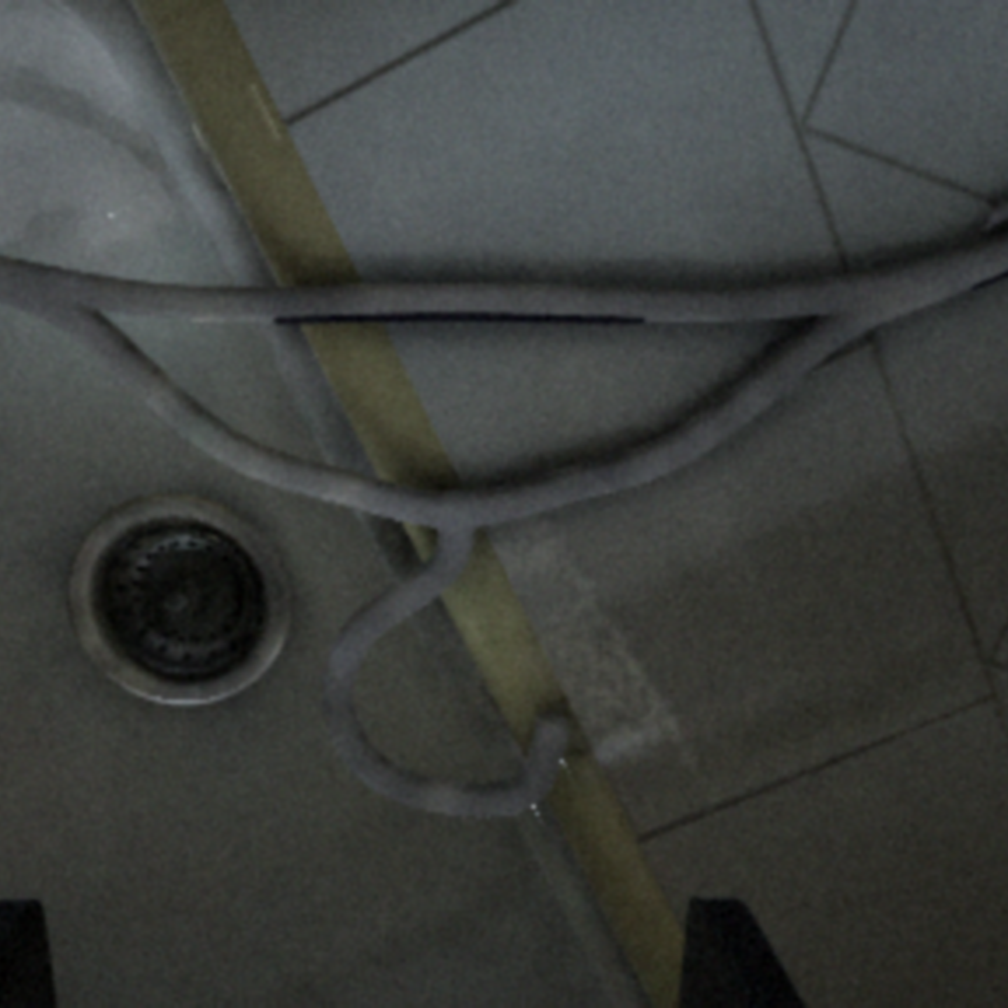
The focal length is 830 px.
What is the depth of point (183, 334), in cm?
38.1
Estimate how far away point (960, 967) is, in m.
0.254
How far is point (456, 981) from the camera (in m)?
0.386
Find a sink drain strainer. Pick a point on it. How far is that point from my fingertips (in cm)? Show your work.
Where the fingertips would meet: pixel (367, 886), depth ≈ 12.4 cm
Sink drain strainer: pixel (173, 586), depth ≈ 43.5 cm
Forward = object depth - fingertip depth = 43.5 - 12.4 = 31.1 cm
Right of the fingertips ≈ -11.3 cm
Down from the fingertips ≈ -1.4 cm
Distance = √(forward² + right² + down²) = √(31.1² + (-11.3)² + (-1.4)²) = 33.1 cm
